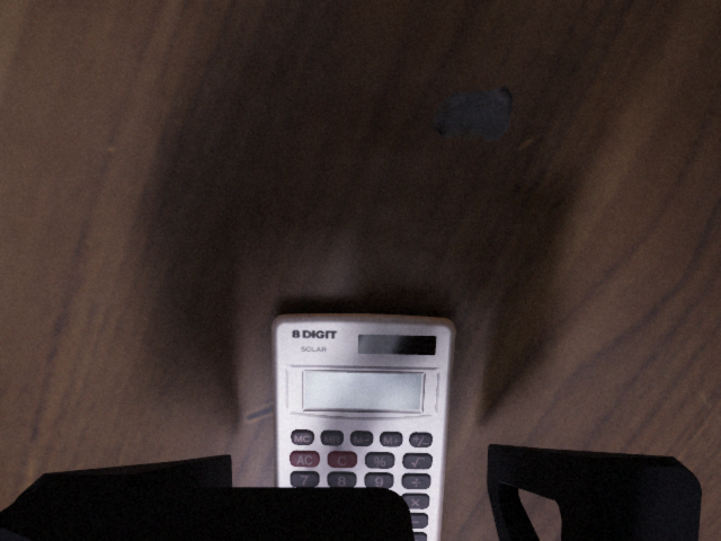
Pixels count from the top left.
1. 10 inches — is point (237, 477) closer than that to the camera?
Yes.
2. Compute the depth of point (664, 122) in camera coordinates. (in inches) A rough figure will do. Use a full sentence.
The depth of point (664, 122) is 7 inches.
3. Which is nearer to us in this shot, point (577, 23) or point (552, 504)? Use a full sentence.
Between point (577, 23) and point (552, 504), the one more in the foreground is point (577, 23).
